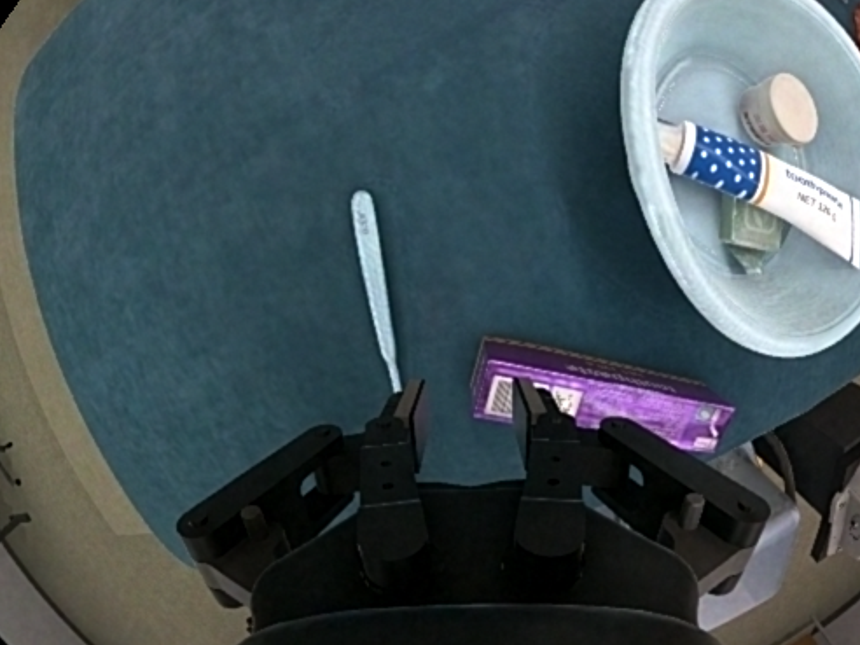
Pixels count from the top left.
Compute the lateral displacement of the cylindrical container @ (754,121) from the center of the fingertips.
right by 21.1 cm
wrist view, how much up or down to line the jaws with the light blue toothbrush @ (380,312)?
up by 1.7 cm
Would a 7 cm advance of the TCP along its approach vector fall short of the light blue toothbrush @ (380,312)? Yes or no?
yes
How far off is the spot at pixel (479,0) from the hand's fingertips?
26.6 cm
Should the TCP slide left or right to align with the light blue toothbrush @ (380,312)?
left
How far above or below the gripper's pointing line is the cylindrical container in the wrist camera image?
up by 16.8 cm
to reach the spot at pixel (530,282) the gripper should move how much each direction in its frame
right by 4.1 cm; up by 3.5 cm; forward by 11.9 cm
